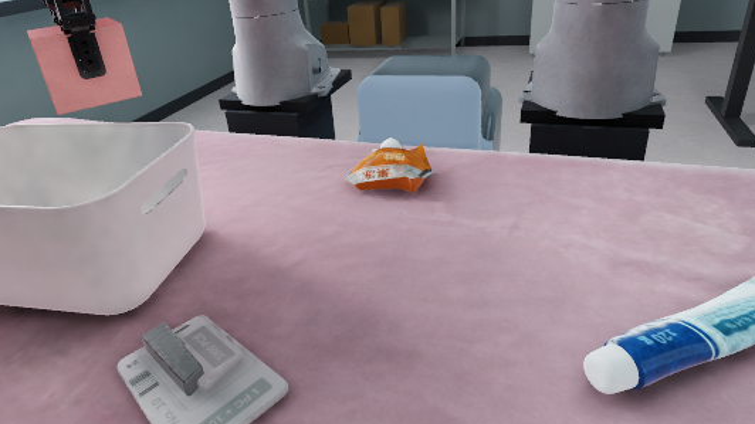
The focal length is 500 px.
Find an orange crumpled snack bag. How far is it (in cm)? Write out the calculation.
Pixel: (369, 172)
Edge pixels: (347, 173), (431, 167)
Apparent size = sqrt((431 - 347)^2 + (173 - 167)^2) = 84 px
True size: about 9.3 cm
Depth = focal length * true size / apparent size = 500 * 9.3 / 84 = 55.4 cm
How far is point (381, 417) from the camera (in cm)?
30.0
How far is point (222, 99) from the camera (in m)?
0.88
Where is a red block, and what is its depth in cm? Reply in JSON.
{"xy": [61, 65], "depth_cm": 43.1}
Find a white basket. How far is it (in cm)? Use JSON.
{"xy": [57, 212], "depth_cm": 34.3}
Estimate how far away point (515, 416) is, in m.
0.29
